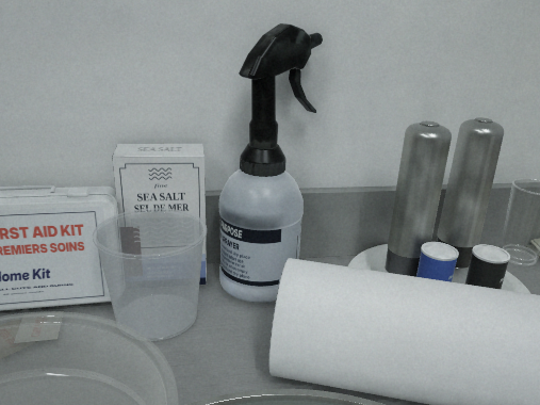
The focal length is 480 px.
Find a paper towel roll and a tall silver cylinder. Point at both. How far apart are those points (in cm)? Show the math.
Paper towel roll: pixel (401, 324), depth ≈ 41.9 cm
Tall silver cylinder: pixel (413, 201), depth ≈ 54.7 cm
Gap in the image plane ≈ 11.9 cm
Depth gap = 54.7 − 41.9 = 12.8 cm
Straight-line distance = √(gap in the image plane² + depth gap²) = √(11.9² + 12.8²) = 17.5 cm
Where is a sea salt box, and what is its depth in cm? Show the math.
Position in the image: (185, 182)
Edge pixels: (115, 183), (205, 183)
Span in pixels = 205 − 115 = 90 px
Physical span ≈ 9.9 cm
Depth = focal length × physical span / span in pixels = 480 × 9.9 / 90 = 52.8 cm
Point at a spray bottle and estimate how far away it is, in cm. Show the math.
Position in the image: (260, 220)
Edge pixels: (250, 301), (283, 23)
Span in pixels = √((283 − 250)² + (301 − 23)²) = 280 px
Physical span ≈ 31.4 cm
Depth = focal length × physical span / span in pixels = 480 × 31.4 / 280 = 53.8 cm
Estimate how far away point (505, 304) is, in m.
0.428
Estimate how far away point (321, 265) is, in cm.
46.6
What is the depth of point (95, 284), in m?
0.547
